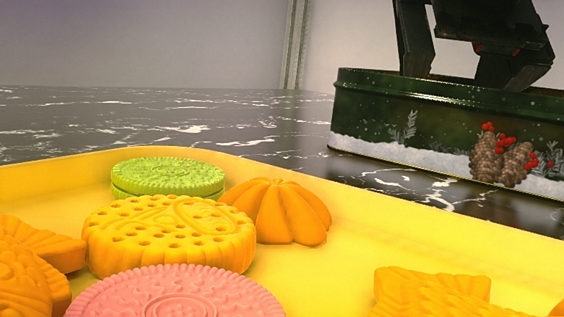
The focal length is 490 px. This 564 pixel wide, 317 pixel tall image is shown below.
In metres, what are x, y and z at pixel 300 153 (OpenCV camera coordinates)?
(0.012, -0.003, 0.323)

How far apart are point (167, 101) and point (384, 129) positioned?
0.259 metres

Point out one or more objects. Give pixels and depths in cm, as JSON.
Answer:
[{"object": "orange cookie", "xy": [280, 216], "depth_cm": 16.4}, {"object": "dark green box", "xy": [511, 150], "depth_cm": 27.6}]

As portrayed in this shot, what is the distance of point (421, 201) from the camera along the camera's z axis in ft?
0.803

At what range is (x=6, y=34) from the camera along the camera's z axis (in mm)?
547

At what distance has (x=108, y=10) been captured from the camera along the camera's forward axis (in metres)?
0.623

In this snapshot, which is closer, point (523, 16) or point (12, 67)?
point (523, 16)

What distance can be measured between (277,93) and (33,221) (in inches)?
21.98

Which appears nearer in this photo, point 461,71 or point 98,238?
point 98,238

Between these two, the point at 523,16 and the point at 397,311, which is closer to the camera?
the point at 397,311

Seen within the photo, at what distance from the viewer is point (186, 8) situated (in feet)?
2.312

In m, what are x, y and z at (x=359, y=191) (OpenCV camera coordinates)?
(0.030, 0.013, 0.190)

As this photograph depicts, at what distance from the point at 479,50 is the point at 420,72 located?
0.142ft

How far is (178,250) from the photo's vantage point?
4.87 inches

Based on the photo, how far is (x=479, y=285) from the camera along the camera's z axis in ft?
0.389

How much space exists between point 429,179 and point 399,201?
0.119 m

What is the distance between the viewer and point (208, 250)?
12.7cm

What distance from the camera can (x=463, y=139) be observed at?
291 millimetres
